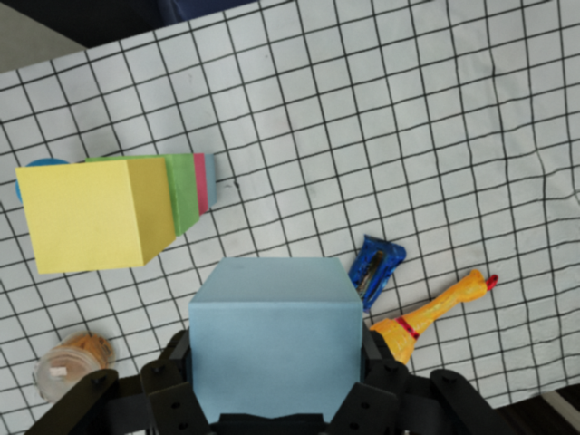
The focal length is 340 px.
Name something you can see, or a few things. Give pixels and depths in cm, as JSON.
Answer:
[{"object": "orange rubber chicken", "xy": [404, 329], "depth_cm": 49.5}, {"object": "yellow cube", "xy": [82, 206], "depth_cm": 21.8}, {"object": "green cube", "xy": [181, 201], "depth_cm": 30.2}, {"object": "clear plastic jar", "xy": [96, 345], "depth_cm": 50.6}]

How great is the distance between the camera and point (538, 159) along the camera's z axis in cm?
49.2

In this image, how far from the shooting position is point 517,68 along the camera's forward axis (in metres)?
0.470

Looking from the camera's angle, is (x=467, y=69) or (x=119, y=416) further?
(x=467, y=69)

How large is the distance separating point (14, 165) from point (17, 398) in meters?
0.376

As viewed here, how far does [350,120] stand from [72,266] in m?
0.381

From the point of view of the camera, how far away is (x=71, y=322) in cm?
52.8

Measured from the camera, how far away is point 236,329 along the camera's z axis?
0.138m

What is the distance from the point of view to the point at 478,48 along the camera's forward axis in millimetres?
465

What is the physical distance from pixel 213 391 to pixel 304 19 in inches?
18.00

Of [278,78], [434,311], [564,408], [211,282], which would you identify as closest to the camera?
[211,282]

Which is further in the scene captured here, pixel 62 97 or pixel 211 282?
pixel 62 97

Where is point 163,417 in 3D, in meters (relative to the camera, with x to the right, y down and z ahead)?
(-0.034, 0.054, 0.093)

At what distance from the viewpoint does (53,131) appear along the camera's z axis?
47.3cm

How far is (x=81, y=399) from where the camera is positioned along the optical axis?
107mm

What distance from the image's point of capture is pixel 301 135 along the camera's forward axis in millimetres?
482

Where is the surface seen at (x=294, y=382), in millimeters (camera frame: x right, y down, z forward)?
(2, 68, 141)

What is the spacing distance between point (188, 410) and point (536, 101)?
22.84 inches
